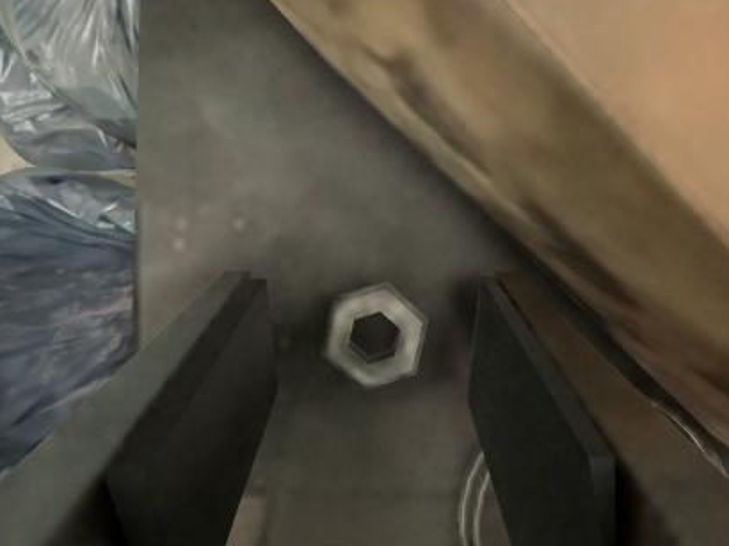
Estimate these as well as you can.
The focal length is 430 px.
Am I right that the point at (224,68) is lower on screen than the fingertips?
No

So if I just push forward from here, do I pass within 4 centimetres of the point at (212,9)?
No

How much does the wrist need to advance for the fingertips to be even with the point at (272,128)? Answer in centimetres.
Around 2.6 centimetres

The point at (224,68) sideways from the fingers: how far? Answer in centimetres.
Left: 2.9 centimetres

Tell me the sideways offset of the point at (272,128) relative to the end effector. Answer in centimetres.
Left: 2.0 centimetres

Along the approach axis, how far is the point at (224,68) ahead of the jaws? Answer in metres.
Around 0.030 metres

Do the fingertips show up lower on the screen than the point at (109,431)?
No

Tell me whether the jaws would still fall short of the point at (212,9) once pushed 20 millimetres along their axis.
Yes

